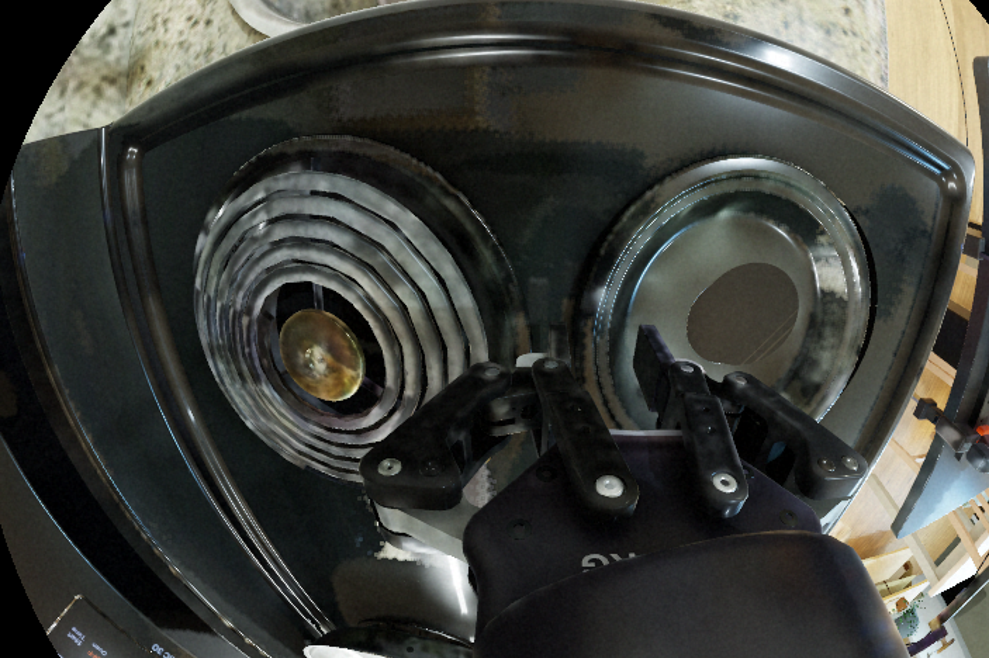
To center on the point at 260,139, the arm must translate left.
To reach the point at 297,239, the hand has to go left.
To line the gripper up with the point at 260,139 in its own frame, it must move 107 mm up.
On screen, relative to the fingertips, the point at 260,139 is higher.
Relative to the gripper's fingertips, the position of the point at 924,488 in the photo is lower.
